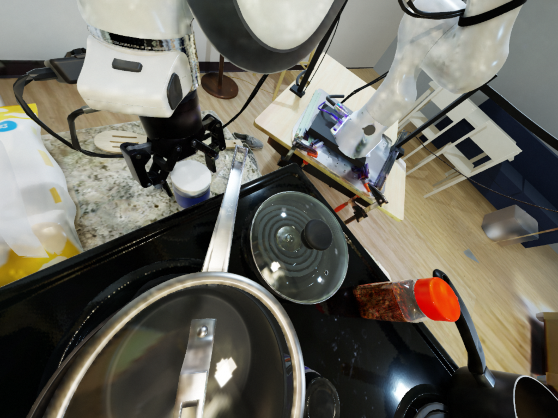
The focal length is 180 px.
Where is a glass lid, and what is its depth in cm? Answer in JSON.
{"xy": [286, 236], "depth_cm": 30.2}
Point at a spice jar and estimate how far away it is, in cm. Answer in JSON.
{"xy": [371, 299], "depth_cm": 32.3}
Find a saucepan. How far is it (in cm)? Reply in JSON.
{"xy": [222, 254], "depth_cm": 20.7}
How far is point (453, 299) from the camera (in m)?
0.253
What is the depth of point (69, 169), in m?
0.332
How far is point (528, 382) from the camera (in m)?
0.323
